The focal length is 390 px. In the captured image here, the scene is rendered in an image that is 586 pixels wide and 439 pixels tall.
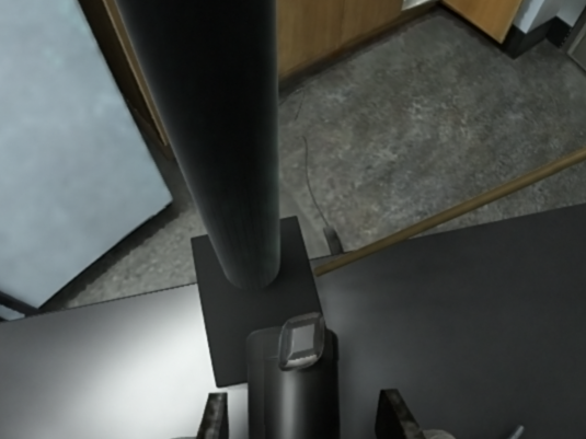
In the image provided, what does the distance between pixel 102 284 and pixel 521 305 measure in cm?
106.3

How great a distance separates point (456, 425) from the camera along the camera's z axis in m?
0.178

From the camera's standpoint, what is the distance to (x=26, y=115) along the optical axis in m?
0.523

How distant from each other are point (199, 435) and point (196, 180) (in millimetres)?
77

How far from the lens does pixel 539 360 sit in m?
0.193

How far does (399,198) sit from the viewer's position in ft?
3.767

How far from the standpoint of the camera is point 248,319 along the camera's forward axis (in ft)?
0.626

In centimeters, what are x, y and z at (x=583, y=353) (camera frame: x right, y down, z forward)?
(18.9, 7.8, 19.5)

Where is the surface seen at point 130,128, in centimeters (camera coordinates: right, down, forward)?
(-31.8, -18.8, 72.7)

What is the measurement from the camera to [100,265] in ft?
3.408

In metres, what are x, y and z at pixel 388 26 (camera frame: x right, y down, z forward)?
(0.394, -0.791, 1.457)

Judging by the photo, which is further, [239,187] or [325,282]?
[325,282]

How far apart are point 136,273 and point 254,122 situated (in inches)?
41.39

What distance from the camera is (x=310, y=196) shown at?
1143mm

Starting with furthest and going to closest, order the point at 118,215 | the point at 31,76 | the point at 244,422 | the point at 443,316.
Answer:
1. the point at 118,215
2. the point at 31,76
3. the point at 443,316
4. the point at 244,422

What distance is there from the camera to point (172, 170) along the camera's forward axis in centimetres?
117.6

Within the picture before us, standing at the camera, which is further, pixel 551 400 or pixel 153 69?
pixel 551 400

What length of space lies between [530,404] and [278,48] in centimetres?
107.5

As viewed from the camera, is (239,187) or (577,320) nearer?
(239,187)

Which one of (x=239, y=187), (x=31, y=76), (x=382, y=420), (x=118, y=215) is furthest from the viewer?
(x=118, y=215)

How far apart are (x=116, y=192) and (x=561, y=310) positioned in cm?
85.1

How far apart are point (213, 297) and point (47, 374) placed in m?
0.110

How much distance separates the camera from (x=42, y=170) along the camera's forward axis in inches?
24.54
